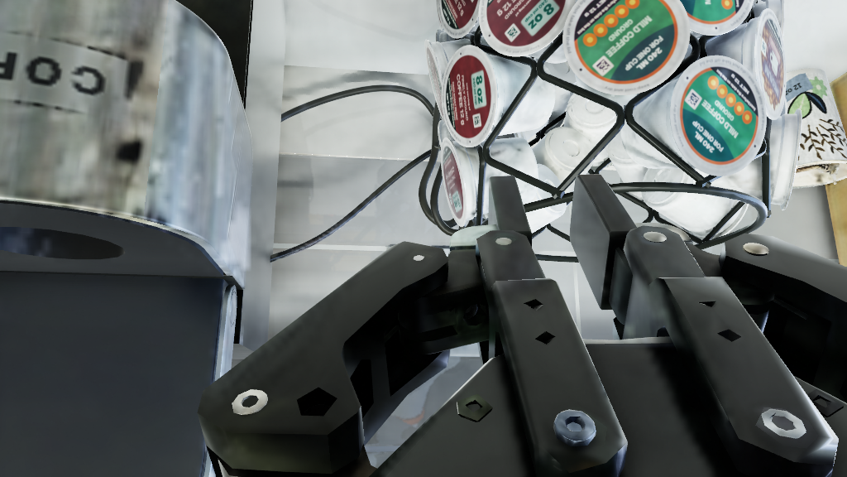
Getting the TCP in line with pixel (187, 251) takes 13.8 centimetres left and 5.2 centimetres down.
Relative to the gripper, pixel (474, 47) is on the left.
Lining my fingers up with the black wire coffee pod rack at (558, 195) takes a sideways move of 2.5 centimetres right.
I can touch pixel (161, 212) with my fingertips by moving 13.2 centimetres left, 2.1 centimetres down and 3.9 centimetres forward.
In the camera picture, the vertical way to aim at pixel (474, 47) is up.
